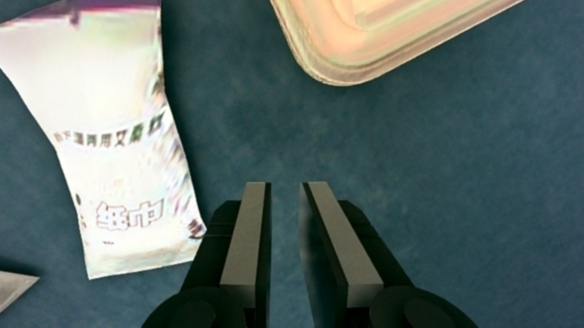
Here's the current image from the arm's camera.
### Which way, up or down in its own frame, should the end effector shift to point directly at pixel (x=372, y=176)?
down

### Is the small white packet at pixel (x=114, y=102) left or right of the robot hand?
left

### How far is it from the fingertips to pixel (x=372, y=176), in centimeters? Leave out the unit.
20

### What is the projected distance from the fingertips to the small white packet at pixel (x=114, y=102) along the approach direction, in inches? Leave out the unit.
5

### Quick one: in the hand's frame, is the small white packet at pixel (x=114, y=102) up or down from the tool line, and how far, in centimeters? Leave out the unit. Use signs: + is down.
-2

